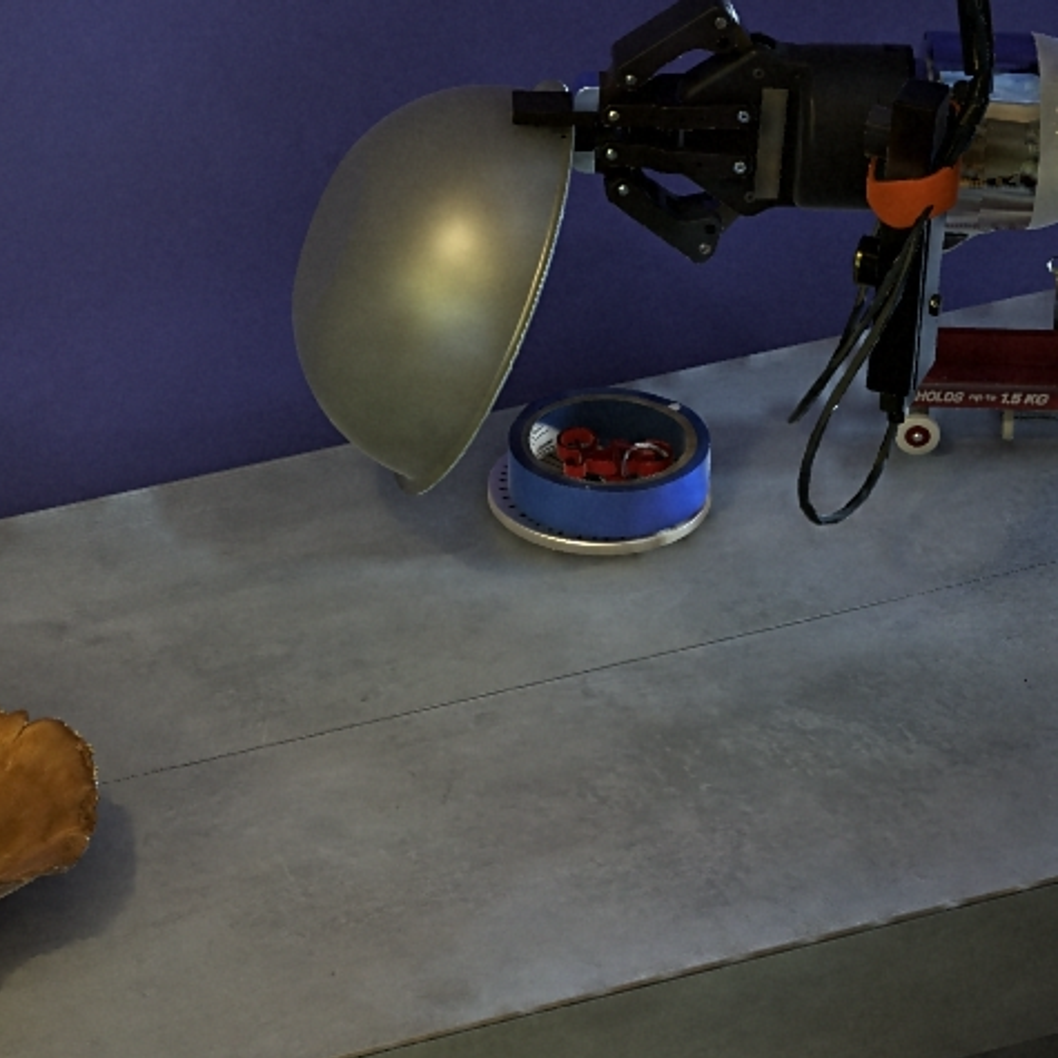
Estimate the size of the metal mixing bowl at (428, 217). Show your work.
True size ~ 17.3 cm
Edges: (361, 451), (483, 84)
Size in pixels = sqrt((483 - 361)**2 + (451 - 84)**2) = 387 px
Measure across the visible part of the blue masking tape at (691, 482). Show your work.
True size ~ 9.3 cm
Edges: (508, 462), (709, 462)
Size in pixels = 709 - 508 = 201 px
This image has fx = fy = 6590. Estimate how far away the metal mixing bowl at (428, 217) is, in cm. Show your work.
Depth = focal length * true size / size in pixels = 6590 * 17.3 / 387 = 294.6 cm
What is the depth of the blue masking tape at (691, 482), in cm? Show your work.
Depth = focal length * true size / size in pixels = 6590 * 9.3 / 201 = 304.9 cm
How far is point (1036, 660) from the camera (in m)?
2.94
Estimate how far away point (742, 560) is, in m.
3.02
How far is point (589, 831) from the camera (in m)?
2.83
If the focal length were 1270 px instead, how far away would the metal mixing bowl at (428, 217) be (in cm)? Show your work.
Depth = focal length * true size / size in pixels = 1270 * 17.3 / 387 = 56.8 cm
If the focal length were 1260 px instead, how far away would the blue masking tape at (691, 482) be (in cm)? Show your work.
Depth = focal length * true size / size in pixels = 1260 * 9.3 / 201 = 58.3 cm
